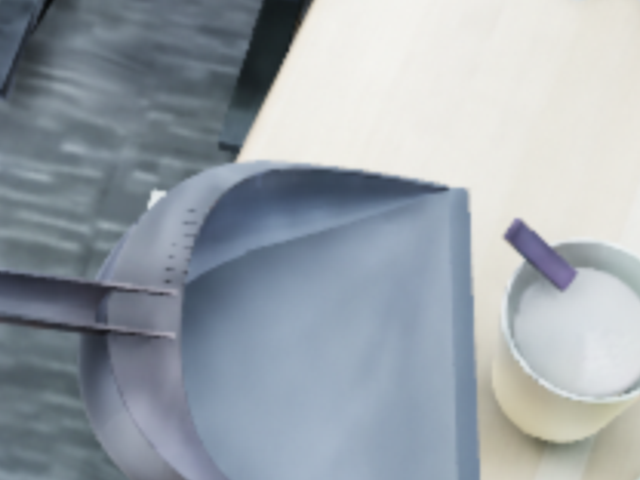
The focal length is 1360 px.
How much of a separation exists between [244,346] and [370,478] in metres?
0.099

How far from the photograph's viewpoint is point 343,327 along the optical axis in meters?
0.749

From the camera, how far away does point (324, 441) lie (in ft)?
2.375

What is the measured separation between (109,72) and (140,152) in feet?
0.500

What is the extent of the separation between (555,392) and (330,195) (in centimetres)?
16.6

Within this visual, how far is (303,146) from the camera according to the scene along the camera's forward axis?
0.967m

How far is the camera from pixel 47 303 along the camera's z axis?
669 millimetres

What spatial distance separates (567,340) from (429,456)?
0.132 metres

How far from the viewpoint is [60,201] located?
2.051 meters

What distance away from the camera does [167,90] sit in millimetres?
2127

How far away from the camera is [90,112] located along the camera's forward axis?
83.11 inches

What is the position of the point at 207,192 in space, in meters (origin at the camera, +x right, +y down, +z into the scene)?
(-0.058, -0.025, 0.699)

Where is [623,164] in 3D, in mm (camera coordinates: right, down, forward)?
(208, -52, 964)

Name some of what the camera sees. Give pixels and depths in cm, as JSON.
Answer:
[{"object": "beige cup", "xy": [512, 373], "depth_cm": 80.7}, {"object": "grey dustpan", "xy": [229, 352], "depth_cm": 74.2}]

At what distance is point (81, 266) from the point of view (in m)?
2.011
